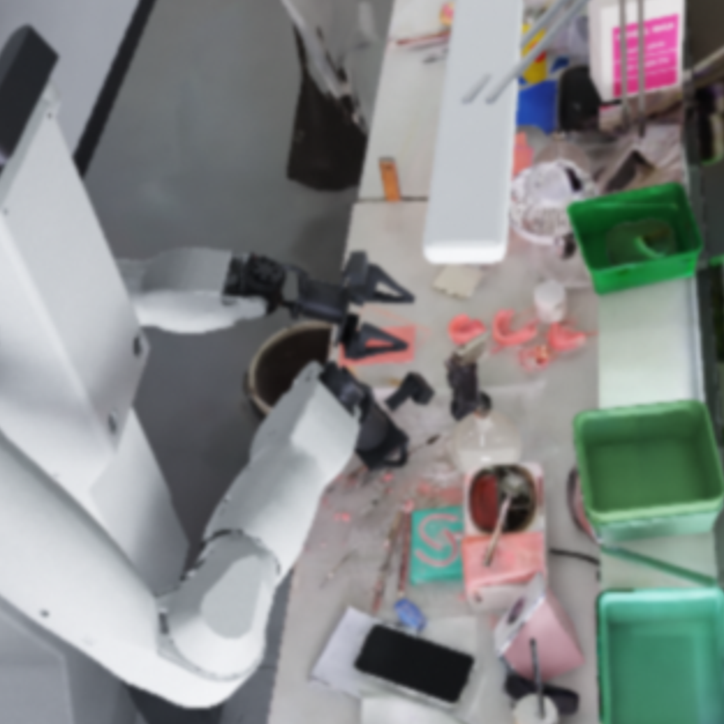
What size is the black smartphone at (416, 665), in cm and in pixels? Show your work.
True span ≈ 15.0 cm
Edges: (360, 645), (469, 684)
Span in the image = √((469 − 360)² + (684 − 645)²) = 116 px
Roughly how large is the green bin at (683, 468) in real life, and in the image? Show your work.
True span ≈ 17.1 cm
Edges: (578, 468), (716, 452)
Span in the image = √((716 − 578)² + (468 − 452)²) = 139 px
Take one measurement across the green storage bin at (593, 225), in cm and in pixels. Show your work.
True span ≈ 17.6 cm
Edges: (581, 249), (695, 224)
Span in the image = √((695 − 581)² + (249 − 224)²) = 117 px
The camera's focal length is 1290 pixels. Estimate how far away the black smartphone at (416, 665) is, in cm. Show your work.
Depth = focal length × true span / span in the image = 1290 × 15.0 / 116 = 166.8 cm
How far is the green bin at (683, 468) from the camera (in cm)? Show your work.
Depth = focal length × true span / span in the image = 1290 × 17.1 / 139 = 158.7 cm
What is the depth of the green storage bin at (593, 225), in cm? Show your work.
Depth = focal length × true span / span in the image = 1290 × 17.6 / 117 = 194.1 cm
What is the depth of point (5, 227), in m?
1.303
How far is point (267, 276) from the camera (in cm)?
180.7
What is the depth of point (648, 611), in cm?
150.2
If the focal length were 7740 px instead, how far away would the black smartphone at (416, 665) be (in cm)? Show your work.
Depth = focal length × true span / span in the image = 7740 × 15.0 / 116 = 1000.9 cm
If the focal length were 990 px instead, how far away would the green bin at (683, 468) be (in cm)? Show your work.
Depth = focal length × true span / span in the image = 990 × 17.1 / 139 = 121.8 cm
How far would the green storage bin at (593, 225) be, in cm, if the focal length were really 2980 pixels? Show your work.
Depth = focal length × true span / span in the image = 2980 × 17.6 / 117 = 448.3 cm
